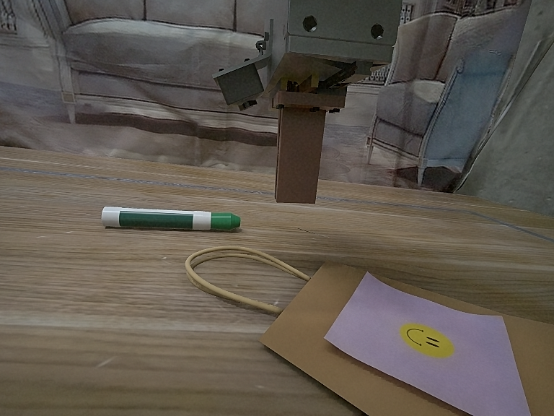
Question: Which object, the point at (473,403) or the light purple paper note @ (376,316), has more distance to the camera?
Answer: The light purple paper note @ (376,316).

Question: Of the point at (144,328) and the point at (423,401), which lies nearer to the camera?
Answer: The point at (423,401).

Question: depth from camera for the point at (362,327)
Answer: 14.1 centimeters.

Question: Where along the depth axis is the point at (225,92), counting from the camera?
Answer: 16.3 centimeters.

Question: please estimate depth for the point at (56,159)
Answer: 58.1 centimeters.

Question: Give me the range from the camera to the point at (225,276).
Answer: 19.5 centimeters.

Question: Estimate the distance that separates the light purple paper note @ (376,316) and the point at (144,328).
Answer: 11.9 centimeters.

